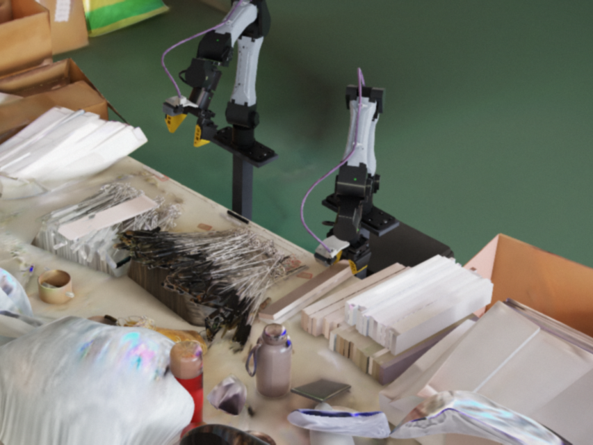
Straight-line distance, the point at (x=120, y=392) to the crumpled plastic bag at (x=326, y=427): 43 cm.
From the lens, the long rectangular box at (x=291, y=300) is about 321 cm away.
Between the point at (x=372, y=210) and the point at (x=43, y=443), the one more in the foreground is the point at (x=43, y=443).
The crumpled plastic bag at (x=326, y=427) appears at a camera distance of 277 cm.
